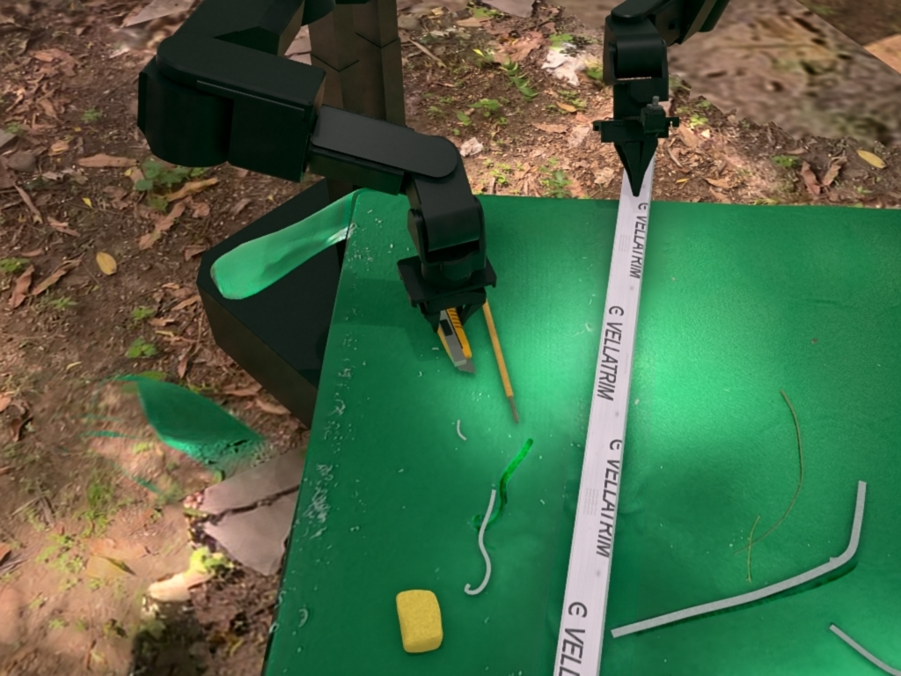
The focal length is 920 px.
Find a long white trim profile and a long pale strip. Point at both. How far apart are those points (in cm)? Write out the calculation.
Long white trim profile: at (578, 631), depth ≈ 86.2 cm
Long pale strip: at (706, 608), depth ≈ 90.3 cm
Offset in the image plane ≈ 13.2 cm
Depth offset = 90.3 - 86.2 = 4.1 cm
Straight-line distance = √(offset in the image plane² + depth offset²) = √(13.2² + 4.1²) = 13.8 cm
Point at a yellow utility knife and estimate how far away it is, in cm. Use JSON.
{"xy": [453, 346], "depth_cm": 109.4}
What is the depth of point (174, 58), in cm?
91.0
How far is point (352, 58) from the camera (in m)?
1.530
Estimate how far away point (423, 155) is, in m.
0.960
